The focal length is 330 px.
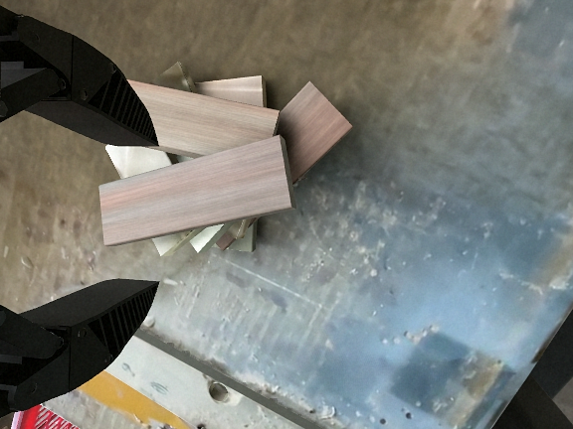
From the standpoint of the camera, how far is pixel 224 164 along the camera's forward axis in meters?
0.22

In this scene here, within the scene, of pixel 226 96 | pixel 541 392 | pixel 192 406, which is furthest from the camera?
pixel 541 392

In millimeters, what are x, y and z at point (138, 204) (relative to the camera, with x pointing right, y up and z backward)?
(-107, 8, -236)

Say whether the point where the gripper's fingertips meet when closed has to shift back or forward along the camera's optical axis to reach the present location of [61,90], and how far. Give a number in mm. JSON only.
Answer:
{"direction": "back", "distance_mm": 71}

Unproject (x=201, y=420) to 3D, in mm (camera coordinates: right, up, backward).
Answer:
(-90, -215, -345)

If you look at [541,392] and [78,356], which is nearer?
[78,356]

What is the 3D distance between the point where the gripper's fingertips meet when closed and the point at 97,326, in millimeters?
71

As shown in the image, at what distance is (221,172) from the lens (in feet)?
0.72

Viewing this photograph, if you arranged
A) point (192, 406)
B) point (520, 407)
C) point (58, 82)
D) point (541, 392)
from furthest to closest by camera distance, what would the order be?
point (541, 392) > point (520, 407) > point (192, 406) > point (58, 82)

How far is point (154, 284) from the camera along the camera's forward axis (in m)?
0.16

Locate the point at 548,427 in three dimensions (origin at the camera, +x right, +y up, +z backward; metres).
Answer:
(0.301, -0.247, -0.403)

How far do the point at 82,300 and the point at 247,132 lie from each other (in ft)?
0.50

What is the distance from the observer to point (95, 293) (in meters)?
0.14

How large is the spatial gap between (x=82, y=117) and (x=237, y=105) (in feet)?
0.44

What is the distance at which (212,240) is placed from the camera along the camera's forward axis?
0.25 m

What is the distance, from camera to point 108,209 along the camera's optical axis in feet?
0.80

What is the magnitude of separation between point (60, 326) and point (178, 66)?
23.4 centimetres

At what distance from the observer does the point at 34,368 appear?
0.315ft

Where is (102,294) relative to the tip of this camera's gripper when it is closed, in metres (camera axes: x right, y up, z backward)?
(-0.003, -0.036, 0.037)

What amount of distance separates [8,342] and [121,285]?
0.07 metres

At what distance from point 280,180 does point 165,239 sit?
0.10 meters

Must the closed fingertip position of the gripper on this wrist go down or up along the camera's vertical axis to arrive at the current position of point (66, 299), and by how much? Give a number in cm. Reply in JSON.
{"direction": "down", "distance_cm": 3.6}

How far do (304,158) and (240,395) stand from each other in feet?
0.80

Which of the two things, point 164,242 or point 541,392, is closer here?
point 164,242

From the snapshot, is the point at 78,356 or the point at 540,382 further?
the point at 540,382

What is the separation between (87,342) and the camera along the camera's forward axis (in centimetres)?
11.5

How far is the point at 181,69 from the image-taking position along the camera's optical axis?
0.28 meters
